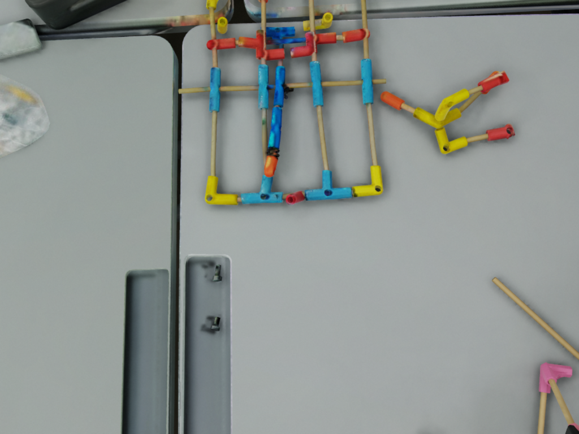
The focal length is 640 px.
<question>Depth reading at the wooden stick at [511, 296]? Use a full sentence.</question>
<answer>Seen from the camera, the wooden stick at [511, 296] lies at a depth of 554 millimetres.</answer>
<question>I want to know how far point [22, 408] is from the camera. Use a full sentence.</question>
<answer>Seen from the camera, point [22, 408] lies at a depth of 564 millimetres.</answer>
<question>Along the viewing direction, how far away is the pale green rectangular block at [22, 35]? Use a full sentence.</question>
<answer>The estimated depth of the pale green rectangular block at [22, 35] from the camera is 620 millimetres.</answer>
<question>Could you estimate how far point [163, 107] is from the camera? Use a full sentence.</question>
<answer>In this image, the depth of point [163, 107] is roughly 608 millimetres.</answer>
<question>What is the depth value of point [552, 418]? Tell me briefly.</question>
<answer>Along the camera's viewing axis, point [552, 418] is 540 millimetres out.</answer>
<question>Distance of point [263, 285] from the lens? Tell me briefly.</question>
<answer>From the lens, point [263, 285] is about 572 millimetres away.</answer>
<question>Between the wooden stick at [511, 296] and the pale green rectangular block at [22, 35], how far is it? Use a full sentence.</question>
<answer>The direct distance between the pale green rectangular block at [22, 35] and the wooden stick at [511, 296] works out to 514 millimetres.</answer>
